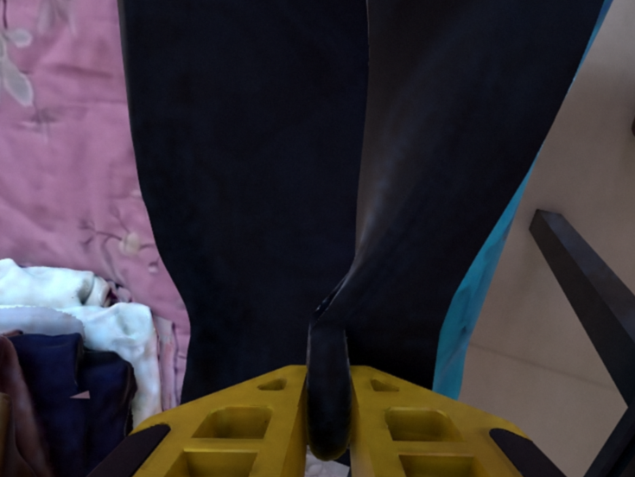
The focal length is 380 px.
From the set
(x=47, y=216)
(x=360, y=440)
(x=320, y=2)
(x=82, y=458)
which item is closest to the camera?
(x=360, y=440)

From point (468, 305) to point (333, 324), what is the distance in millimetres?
278

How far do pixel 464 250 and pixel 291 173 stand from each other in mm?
215

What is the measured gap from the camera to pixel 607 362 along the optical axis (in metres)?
0.350

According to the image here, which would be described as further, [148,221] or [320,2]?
[148,221]

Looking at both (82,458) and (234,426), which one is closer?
(234,426)

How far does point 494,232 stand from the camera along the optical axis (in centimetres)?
30.0

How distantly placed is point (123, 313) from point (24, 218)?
0.508ft

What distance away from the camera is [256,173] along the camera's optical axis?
11.20 inches

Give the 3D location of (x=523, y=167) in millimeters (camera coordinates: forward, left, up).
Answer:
(71, -39, 13)

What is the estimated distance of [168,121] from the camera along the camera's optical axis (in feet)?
0.926

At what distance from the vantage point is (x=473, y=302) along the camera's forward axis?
1.077 ft

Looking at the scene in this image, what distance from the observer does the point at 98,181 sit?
1.162 feet

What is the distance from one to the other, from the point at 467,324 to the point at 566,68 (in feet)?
1.002

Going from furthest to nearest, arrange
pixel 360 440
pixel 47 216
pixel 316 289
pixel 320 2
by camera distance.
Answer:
1. pixel 47 216
2. pixel 316 289
3. pixel 320 2
4. pixel 360 440

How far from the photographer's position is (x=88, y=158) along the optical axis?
35.3 centimetres

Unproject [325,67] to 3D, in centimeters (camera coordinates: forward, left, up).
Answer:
(24.9, -0.5, 11.3)

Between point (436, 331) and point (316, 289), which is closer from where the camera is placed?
point (436, 331)

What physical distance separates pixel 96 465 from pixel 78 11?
0.396m

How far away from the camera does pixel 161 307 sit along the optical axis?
14.83 inches

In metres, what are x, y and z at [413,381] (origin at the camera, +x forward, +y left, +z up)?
(0.085, -0.022, -0.032)

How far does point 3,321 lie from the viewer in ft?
1.151

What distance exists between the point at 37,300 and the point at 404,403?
0.424 m
